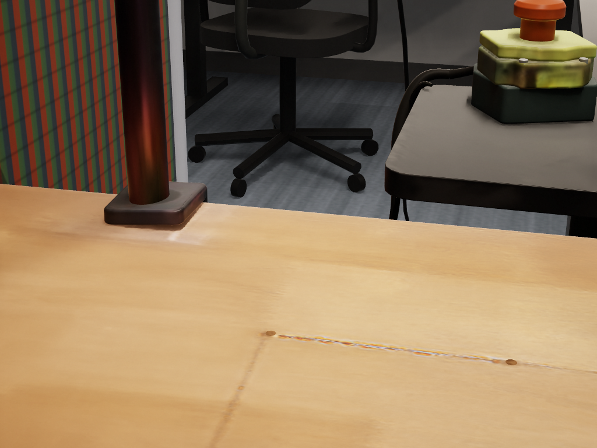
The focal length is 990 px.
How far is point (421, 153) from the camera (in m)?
0.703
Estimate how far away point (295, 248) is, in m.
0.508
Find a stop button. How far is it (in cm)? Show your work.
Location: (504, 73)
Opposite edges: (477, 61), (593, 61)
Span in pixels = 593 - 477 = 116 px
Physical span ≈ 9.1 cm
Distance from the camera = focal length · physical span / span in pixels = 990 · 9.1 / 116 = 77.7 cm
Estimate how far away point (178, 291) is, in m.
0.460
